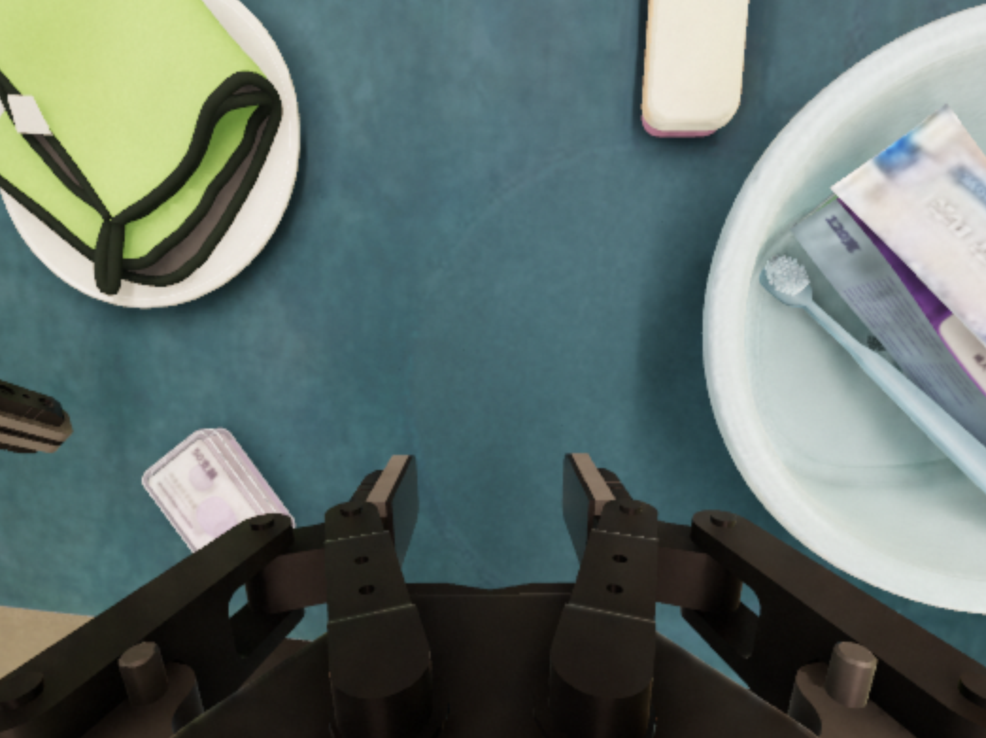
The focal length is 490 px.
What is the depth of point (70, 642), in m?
0.073
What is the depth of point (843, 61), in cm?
28.1
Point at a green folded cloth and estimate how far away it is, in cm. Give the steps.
Pixel: (180, 133)
Edge pixels: (18, 202), (210, 11)
Apparent span = sqrt((210 - 18)^2 + (202 - 11)^2) = 271 px
Physical span ≈ 16.9 cm
Depth = focal length * physical span / apparent span = 490 * 16.9 / 271 = 30.6 cm
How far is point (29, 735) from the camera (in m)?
0.061
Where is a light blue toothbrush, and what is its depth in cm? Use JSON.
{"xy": [775, 278], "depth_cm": 27.7}
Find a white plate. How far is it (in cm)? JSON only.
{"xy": [248, 233], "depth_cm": 30.5}
